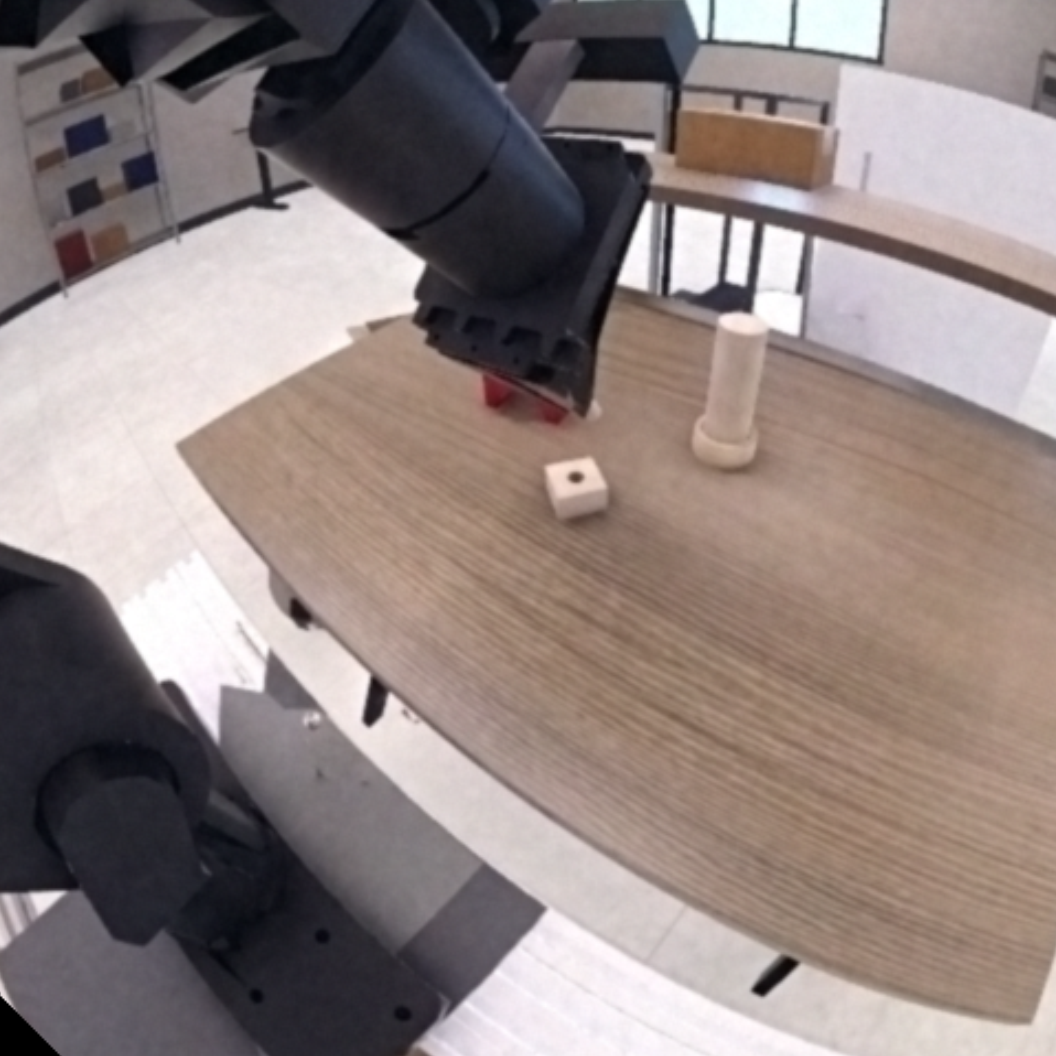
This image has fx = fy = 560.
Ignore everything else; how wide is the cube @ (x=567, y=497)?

31 mm

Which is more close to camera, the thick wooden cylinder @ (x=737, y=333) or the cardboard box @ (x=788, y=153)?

the thick wooden cylinder

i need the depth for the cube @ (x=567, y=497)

303 mm

